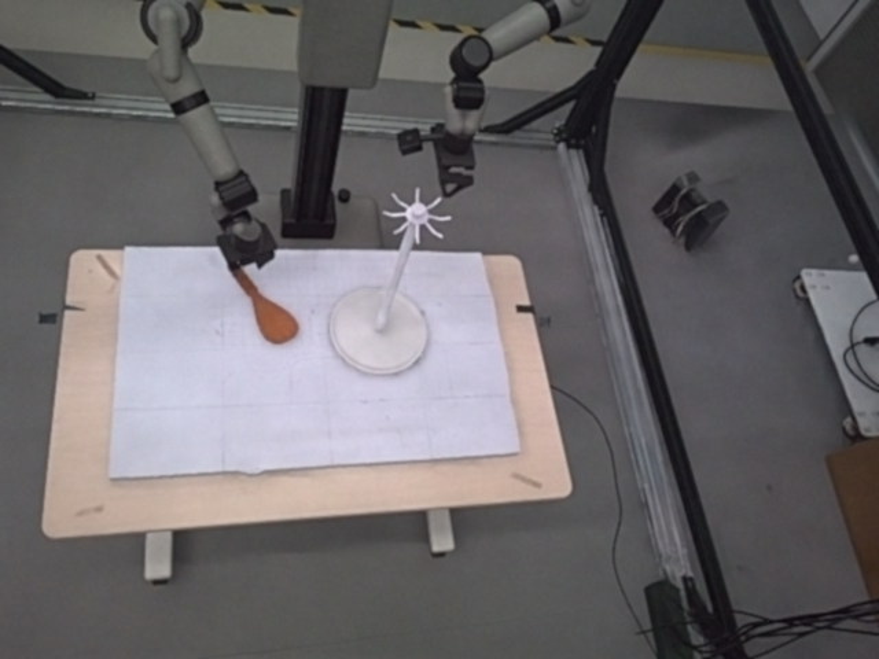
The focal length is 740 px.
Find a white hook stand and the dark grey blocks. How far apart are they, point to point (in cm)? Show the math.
White hook stand: pixel (370, 327), depth ≈ 157.8 cm
Dark grey blocks: pixel (703, 216), depth ≈ 268.3 cm
Gap across the image ≈ 117.3 cm
Depth gap = 268.3 - 157.8 = 110.5 cm
Straight-line distance = √(gap across the image² + depth gap²) = √(117.3² + 110.5²) = 161.2 cm
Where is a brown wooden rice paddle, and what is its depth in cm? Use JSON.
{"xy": [274, 319], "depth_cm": 153.9}
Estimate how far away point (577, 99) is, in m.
2.800
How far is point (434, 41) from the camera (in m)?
3.098
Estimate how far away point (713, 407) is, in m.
2.499
